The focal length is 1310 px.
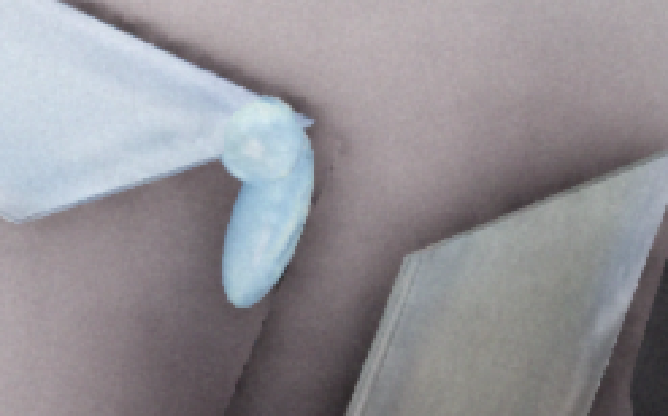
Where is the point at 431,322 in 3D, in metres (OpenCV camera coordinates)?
(0.013, 0.016, 0.178)

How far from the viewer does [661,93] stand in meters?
0.197

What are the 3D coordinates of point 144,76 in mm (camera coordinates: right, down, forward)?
(-24, -17, 169)

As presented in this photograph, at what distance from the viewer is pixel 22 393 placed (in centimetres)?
17.4

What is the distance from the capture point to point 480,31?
0.192m

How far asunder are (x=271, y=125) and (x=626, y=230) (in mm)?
52

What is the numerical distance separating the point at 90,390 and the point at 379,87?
5.9 centimetres

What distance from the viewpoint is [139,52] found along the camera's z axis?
0.169m

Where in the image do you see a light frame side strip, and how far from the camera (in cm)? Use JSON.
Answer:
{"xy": [471, 322], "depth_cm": 17.9}

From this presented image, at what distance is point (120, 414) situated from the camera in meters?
0.176

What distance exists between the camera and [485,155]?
7.53 inches

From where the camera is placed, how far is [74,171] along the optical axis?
166 mm

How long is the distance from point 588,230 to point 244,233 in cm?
4.8

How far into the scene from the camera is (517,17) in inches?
7.59

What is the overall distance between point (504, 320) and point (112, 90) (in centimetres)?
6.1
